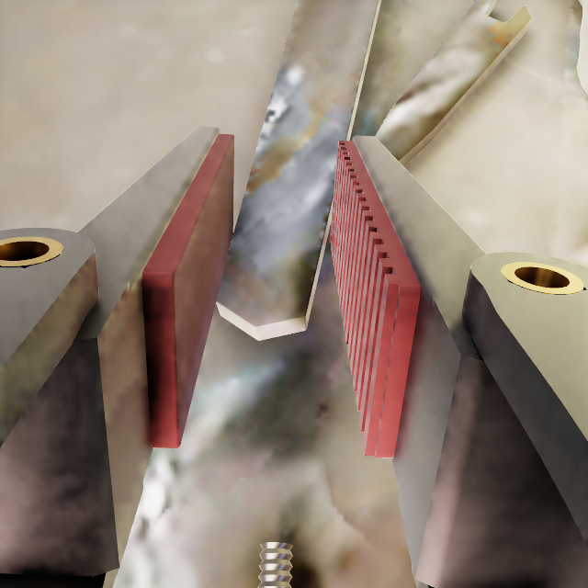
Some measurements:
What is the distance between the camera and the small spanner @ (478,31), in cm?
It's 16.1 centimetres away.
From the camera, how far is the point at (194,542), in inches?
Around 4.4 inches.
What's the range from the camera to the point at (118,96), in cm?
Maybe 16.3 centimetres.
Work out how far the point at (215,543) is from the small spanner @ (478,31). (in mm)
About 142 millimetres, straight-line.
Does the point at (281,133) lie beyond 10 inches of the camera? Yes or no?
No.
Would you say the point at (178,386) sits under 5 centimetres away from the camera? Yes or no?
No.
